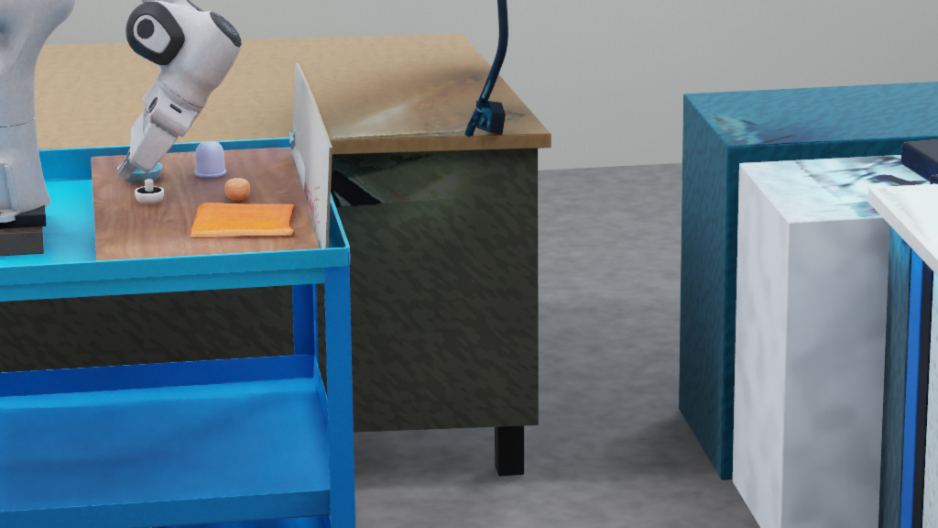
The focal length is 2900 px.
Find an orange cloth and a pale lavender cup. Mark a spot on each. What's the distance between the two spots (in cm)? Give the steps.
Orange cloth: pixel (214, 226), depth: about 443.4 cm
Pale lavender cup: pixel (207, 161), depth: about 470.4 cm
Gap in the image plane: about 11.4 cm
Depth gap = 470.4 - 443.4 = 27.0 cm
Distance = sqrt(gap in the image plane^2 + depth gap^2) = sqrt(11.4^2 + 27.0^2) = 29.3 cm
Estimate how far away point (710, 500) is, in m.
5.46
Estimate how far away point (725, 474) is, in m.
5.55
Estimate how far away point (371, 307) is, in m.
5.41
